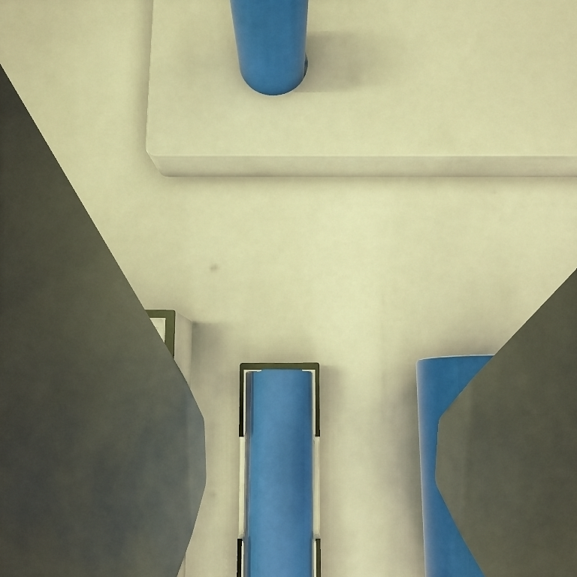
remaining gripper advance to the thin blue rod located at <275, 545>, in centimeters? Close to 1.8 centimeters.
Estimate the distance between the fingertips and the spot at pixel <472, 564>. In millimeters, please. That's about 40 millimeters.
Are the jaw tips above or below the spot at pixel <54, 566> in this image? In the image, the jaw tips are above the spot at pixel <54, 566>.
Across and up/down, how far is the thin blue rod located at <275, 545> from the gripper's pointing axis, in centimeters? The gripper should go 0.8 centimeters left and 3.2 centimeters down.
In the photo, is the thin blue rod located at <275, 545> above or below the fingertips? In the photo, the thin blue rod located at <275, 545> is below the fingertips.
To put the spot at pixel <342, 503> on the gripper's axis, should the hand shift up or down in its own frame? For pointing at the spot at pixel <342, 503>, the required vertical shift in the gripper frame is down.
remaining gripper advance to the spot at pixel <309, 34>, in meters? 0.063 meters along the approach axis.
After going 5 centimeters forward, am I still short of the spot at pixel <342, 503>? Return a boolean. false
